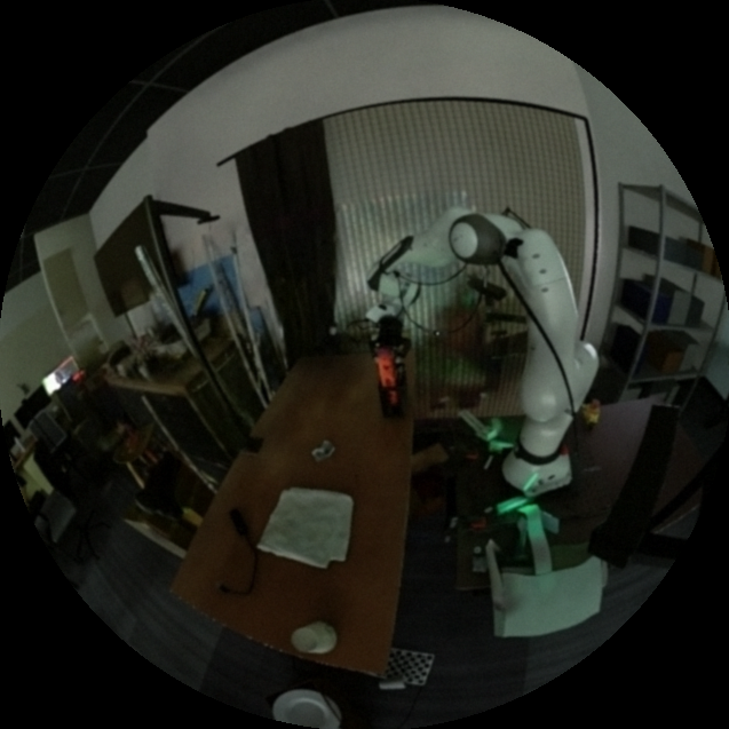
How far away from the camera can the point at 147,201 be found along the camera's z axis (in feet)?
1.192

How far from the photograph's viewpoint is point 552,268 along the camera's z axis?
33.2 centimetres

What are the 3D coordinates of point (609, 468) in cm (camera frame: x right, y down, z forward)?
(80.8, 34.5, 50.3)

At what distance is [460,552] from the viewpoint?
483 mm

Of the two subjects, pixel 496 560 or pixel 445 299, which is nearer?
pixel 496 560

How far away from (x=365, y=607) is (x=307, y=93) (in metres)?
2.163

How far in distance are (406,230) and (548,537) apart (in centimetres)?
130.2

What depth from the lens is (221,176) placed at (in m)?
1.195

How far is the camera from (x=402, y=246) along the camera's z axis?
24.26 inches

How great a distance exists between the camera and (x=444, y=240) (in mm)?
520

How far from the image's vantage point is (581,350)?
382mm

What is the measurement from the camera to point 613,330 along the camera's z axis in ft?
4.190

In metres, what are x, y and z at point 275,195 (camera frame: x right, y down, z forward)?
(-0.452, -0.856, 1.027)

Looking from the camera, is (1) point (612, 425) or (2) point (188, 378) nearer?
(1) point (612, 425)

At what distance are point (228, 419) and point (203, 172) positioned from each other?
1770mm

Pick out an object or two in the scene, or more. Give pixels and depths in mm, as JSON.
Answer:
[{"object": "long orange bar", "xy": [388, 361], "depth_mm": 723}, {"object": "black box", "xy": [386, 407], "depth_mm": 820}, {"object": "white towel", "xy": [288, 533], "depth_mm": 520}, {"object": "large white box", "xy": [527, 592], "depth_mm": 284}]

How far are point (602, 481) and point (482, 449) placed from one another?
0.445m

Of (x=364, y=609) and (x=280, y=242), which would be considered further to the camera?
(x=280, y=242)
